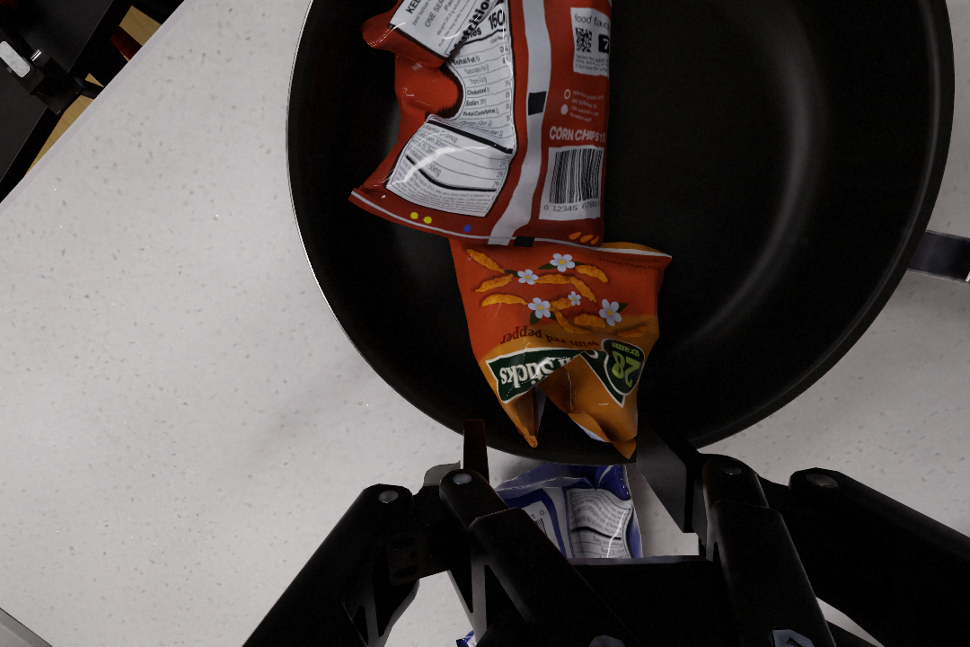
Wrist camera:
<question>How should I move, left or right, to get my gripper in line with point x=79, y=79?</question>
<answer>left</answer>
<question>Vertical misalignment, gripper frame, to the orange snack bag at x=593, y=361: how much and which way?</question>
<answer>0.7 inches up</answer>
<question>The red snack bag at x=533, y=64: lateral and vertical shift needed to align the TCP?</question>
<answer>0.3 inches to the left and 5.5 inches up</answer>
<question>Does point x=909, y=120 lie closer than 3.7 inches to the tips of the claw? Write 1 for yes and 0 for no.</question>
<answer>0</answer>
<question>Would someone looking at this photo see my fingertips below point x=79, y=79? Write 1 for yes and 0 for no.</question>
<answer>1</answer>
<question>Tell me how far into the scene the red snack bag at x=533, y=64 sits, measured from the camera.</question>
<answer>roughly 7.1 inches</answer>
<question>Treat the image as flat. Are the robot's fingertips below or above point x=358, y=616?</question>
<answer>above</answer>
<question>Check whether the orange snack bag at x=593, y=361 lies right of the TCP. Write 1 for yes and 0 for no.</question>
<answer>1</answer>
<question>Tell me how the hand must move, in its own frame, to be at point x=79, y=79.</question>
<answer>12.0 inches to the left, 6.9 inches up and 7.4 inches forward</answer>
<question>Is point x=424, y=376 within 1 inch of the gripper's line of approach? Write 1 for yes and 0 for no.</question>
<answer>0</answer>
